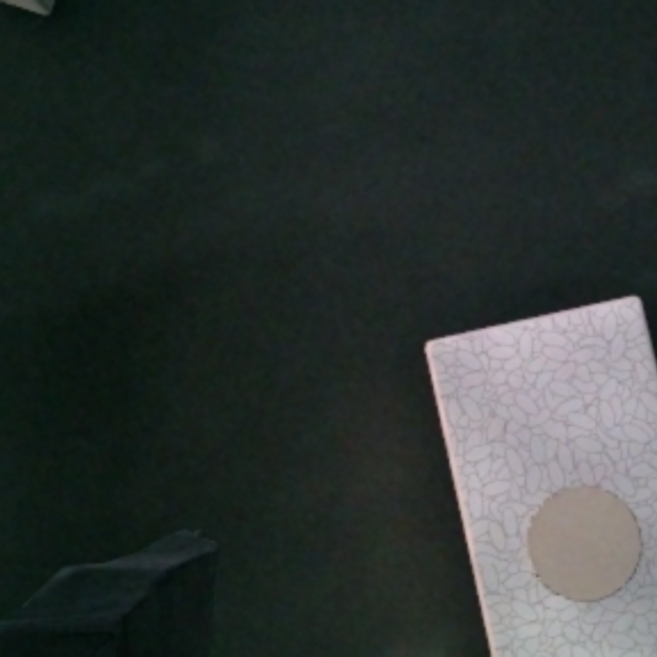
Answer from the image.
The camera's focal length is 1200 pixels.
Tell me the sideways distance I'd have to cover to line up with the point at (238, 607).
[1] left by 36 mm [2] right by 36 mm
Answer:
[1]
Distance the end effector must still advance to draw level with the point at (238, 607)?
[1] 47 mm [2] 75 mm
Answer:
[1]
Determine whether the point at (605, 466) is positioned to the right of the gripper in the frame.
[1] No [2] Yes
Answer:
[2]
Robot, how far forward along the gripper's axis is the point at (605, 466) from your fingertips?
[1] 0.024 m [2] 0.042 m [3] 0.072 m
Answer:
[2]
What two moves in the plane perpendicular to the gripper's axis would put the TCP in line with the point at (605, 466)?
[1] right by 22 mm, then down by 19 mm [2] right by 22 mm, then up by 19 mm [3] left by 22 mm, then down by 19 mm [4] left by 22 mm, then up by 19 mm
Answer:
[1]
